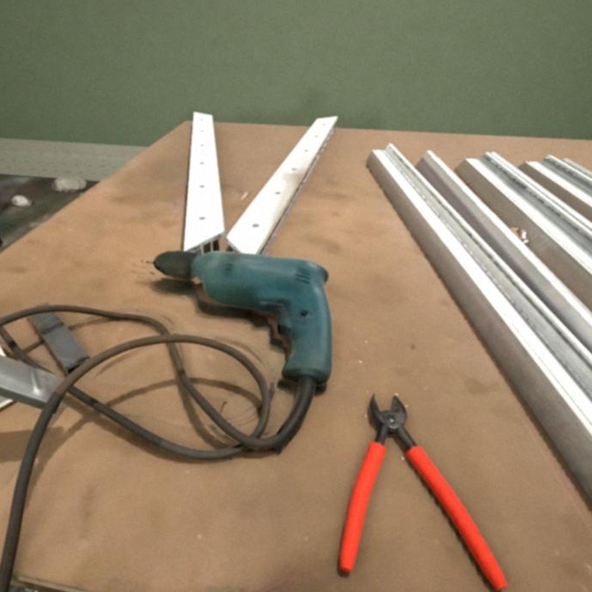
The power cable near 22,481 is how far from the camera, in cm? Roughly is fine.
20 cm
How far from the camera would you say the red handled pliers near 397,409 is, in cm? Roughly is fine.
32 cm
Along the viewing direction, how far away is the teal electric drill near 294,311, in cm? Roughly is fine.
37 cm
